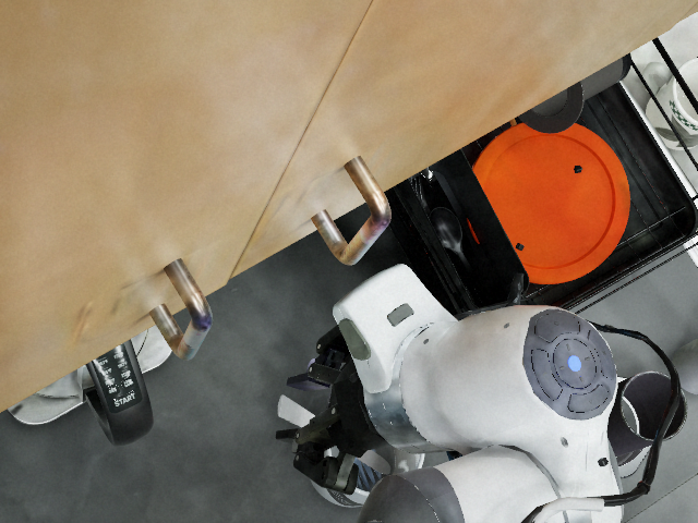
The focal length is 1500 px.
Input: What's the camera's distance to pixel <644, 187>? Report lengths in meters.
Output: Maybe 1.49 meters.
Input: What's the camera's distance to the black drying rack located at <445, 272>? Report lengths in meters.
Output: Maybe 1.32 meters.
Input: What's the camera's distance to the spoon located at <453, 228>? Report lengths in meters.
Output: Maybe 1.34 meters.
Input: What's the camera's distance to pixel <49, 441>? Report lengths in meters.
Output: Maybe 1.34 meters.
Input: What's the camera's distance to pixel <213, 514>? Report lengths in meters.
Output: Maybe 1.35 meters.
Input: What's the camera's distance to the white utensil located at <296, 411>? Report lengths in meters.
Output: Maybe 1.22 meters.
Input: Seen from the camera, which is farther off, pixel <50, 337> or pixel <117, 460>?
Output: It's pixel <117, 460>.
